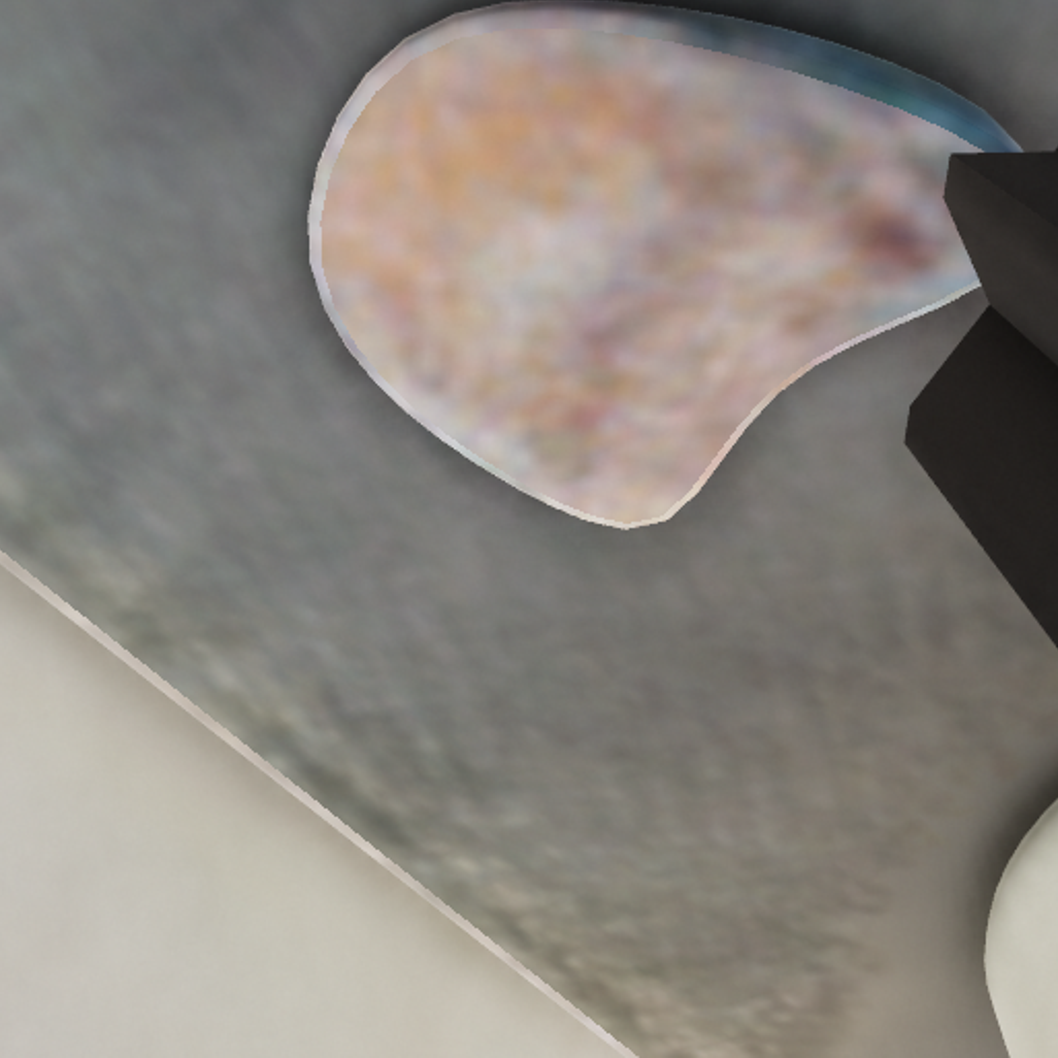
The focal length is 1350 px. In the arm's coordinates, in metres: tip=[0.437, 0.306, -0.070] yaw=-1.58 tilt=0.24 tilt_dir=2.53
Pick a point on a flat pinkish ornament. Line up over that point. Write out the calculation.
Flat pinkish ornament: pixel (597, 153)
Going straight down, the gripper lands at: (426, 130)
Error right in the image ≈ 0.015 m
Error up in the image ≈ -0.001 m
Image right, in the arm's axes = (cos(yaw), sin(yaw)) = (cos(-1.58), sin(-1.58)) = (-0.009, -1.000)
Image up, in the arm's axes = (-sin(yaw), cos(yaw)) = (1.000, -0.009)
Move = error right × image right + error up × image up = 0.015 × (-0.009, -1.000) + (-0.001) × (1.000, -0.009) = (-0.001, -0.015) m
Target = tip + move = (0.437, 0.306) + (-0.001, -0.015) = (0.436, 0.291) m
Distance to move = √((-0.001)² + (-0.015)²) = 0.015 m
Lined up before moving (within 0.02 m)? 0.015 < 0.02, so yes
